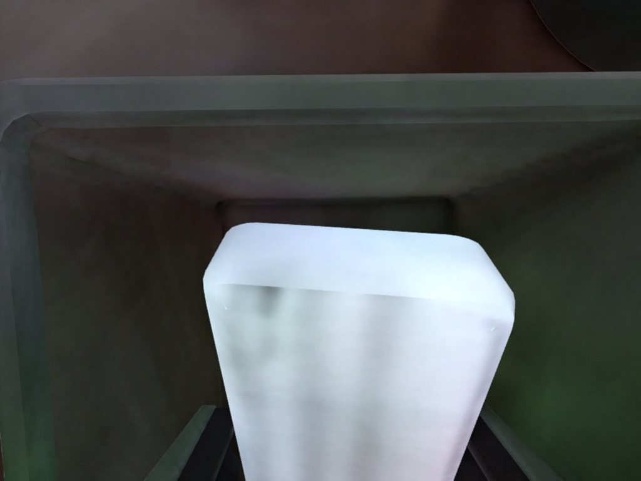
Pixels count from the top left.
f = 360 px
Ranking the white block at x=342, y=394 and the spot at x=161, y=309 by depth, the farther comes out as the spot at x=161, y=309.
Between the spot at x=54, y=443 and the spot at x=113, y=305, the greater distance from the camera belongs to the spot at x=113, y=305.
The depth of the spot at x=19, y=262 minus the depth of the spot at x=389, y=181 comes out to -2.5 inches.
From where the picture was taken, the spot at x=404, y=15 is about 7.3 inches away.
